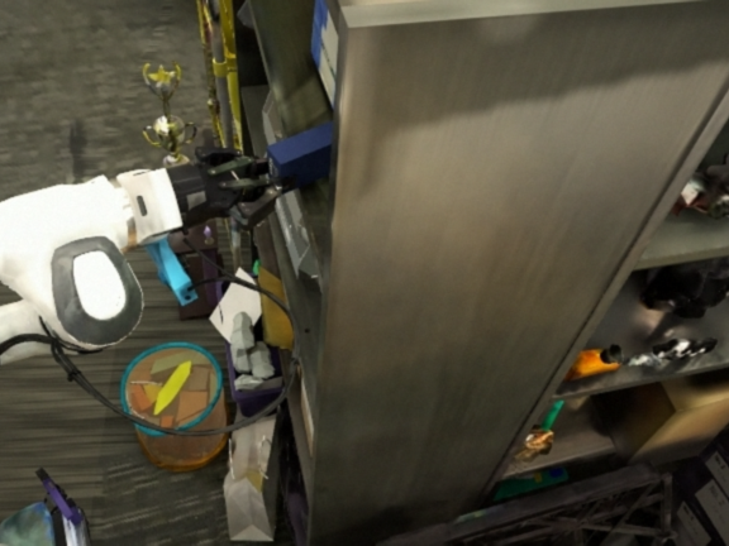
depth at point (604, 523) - 65 inches.
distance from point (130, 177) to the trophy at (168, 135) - 49 inches.
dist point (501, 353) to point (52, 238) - 24 inches.
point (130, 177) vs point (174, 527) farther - Point (174, 527).
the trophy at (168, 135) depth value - 75 inches.
